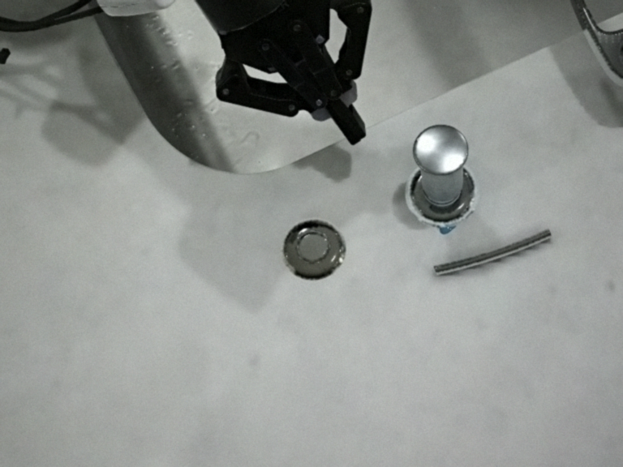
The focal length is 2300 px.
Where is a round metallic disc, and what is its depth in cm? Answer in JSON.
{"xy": [310, 242], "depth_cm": 163.3}
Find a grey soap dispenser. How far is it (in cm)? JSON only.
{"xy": [436, 156], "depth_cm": 156.6}
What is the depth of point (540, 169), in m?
1.645
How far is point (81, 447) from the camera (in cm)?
160.4
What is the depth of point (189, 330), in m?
1.626
